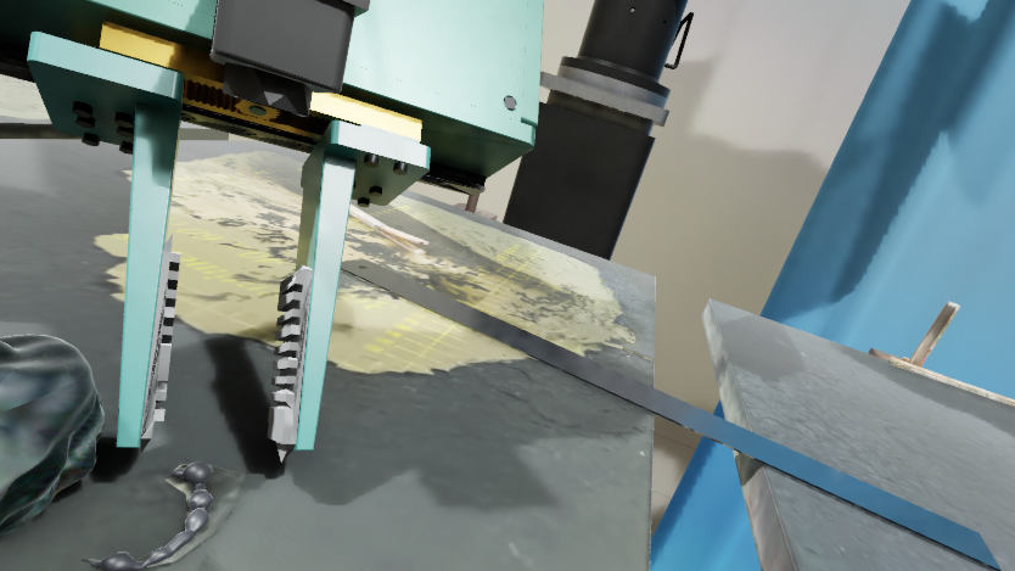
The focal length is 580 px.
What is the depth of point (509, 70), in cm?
16.8
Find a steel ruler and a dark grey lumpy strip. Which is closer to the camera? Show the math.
Steel ruler: pixel (679, 408), depth ≈ 26.5 cm
Dark grey lumpy strip: pixel (214, 499), depth ≈ 13.8 cm
Comparison: 13.8 < 26.5
Closer: dark grey lumpy strip
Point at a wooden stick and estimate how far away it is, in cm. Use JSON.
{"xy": [982, 391], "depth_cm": 46.3}
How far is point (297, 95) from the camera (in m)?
0.118
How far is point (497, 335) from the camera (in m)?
0.281
